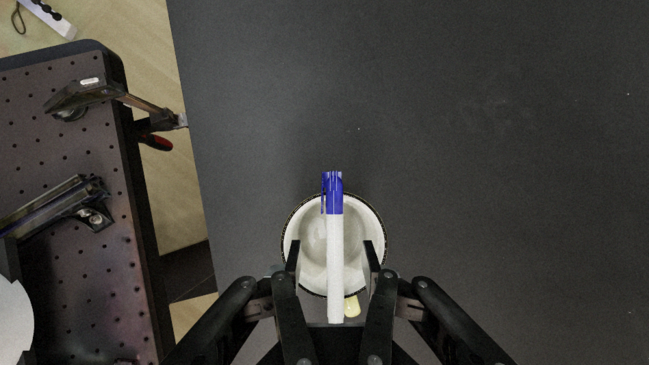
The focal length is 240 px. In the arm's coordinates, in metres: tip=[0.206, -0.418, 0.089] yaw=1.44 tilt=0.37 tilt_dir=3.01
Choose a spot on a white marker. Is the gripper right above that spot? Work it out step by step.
White marker: pixel (333, 270)
Spot straight below the gripper: (331, 246)
Error right in the picture ~ 0.003 m
Error up in the picture ~ -0.020 m
Picture right, in the arm's axes = (cos(yaw), sin(yaw)) = (cos(1.44), sin(1.44)) = (0.130, 0.991)
Picture up, in the arm's axes = (-sin(yaw), cos(yaw)) = (-0.991, 0.130)
Move = error right * picture right + error up * picture up = 0.003 * (0.130, 0.991) + (-0.020) * (-0.991, 0.130) = (0.020, 0.000) m
Target = tip + move = (0.206, -0.418) + (0.020, 0.000) = (0.226, -0.418) m
Length of the move = sqrt(0.020**2 + 0.000**2) = 0.02000 m
Lined up (within 0.02 m)? 0.02000 >= 0.02, so no
